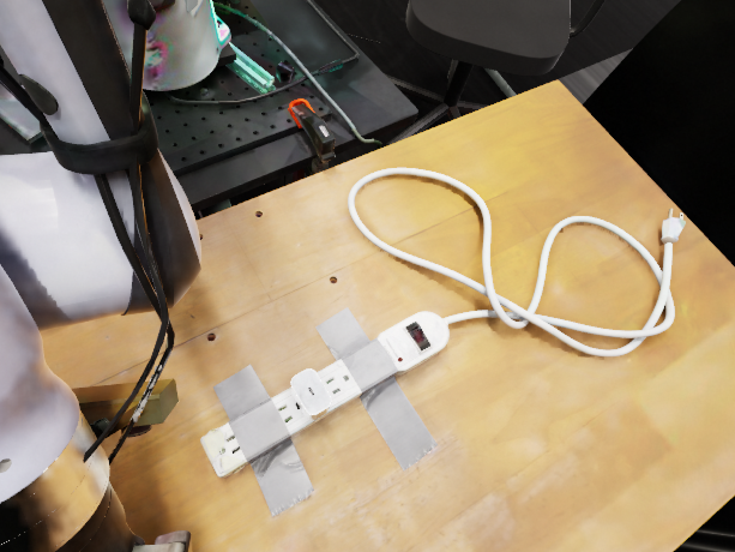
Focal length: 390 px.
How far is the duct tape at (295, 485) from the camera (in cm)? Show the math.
Real size ≈ 14.9 cm
Opposite edges: (233, 375), (294, 504)
Apparent size = √((294 - 233)² + (504 - 375)²) = 143 px
Depth = focal length · real size / apparent size = 390 · 14.9 / 143 = 40.6 cm
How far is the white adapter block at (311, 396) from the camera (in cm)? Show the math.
Real size ≈ 4.7 cm
Opposite edges: (299, 373), (322, 415)
Apparent size = √((322 - 299)² + (415 - 373)²) = 48 px
Depth = focal length · real size / apparent size = 390 · 4.7 / 48 = 38.2 cm
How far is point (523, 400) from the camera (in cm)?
45.3
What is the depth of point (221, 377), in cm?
42.6
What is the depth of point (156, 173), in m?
0.19
